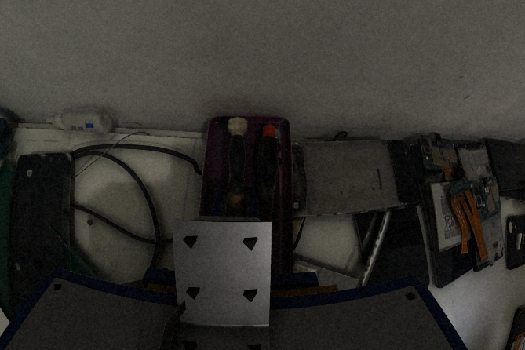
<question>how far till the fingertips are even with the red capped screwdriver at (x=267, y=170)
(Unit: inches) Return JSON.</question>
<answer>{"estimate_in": 0.7}</answer>
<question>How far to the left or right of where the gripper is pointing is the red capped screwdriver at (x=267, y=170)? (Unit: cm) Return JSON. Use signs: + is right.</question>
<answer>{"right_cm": 2.3}</answer>
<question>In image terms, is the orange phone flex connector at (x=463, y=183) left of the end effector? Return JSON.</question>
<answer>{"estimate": false}</answer>
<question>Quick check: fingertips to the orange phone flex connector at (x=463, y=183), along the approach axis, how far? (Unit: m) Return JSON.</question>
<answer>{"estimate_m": 0.014}</answer>
